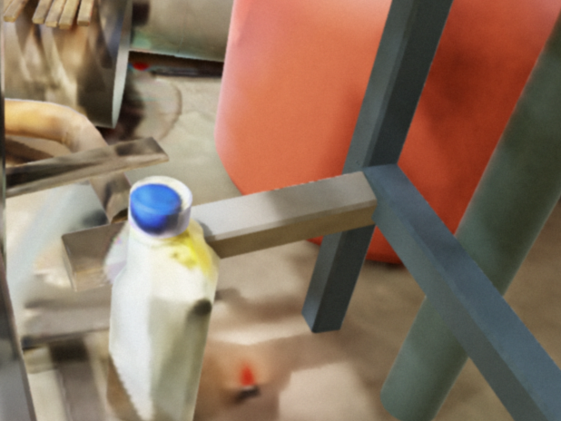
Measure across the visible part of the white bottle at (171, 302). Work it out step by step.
Actual size ≈ 6.5 cm
Opposite edges: (111, 292), (212, 310)
Size in the image = √((212 - 111)² + (310 - 292)²) = 103 px
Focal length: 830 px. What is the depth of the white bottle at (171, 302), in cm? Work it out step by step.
Depth = focal length × actual size / size in the image = 830 × 6.5 / 103 = 52.4 cm
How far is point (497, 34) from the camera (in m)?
0.606
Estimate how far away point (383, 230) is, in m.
0.562
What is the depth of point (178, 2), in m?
0.917
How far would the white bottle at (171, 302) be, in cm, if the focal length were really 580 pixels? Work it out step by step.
Depth = focal length × actual size / size in the image = 580 × 6.5 / 103 = 36.6 cm
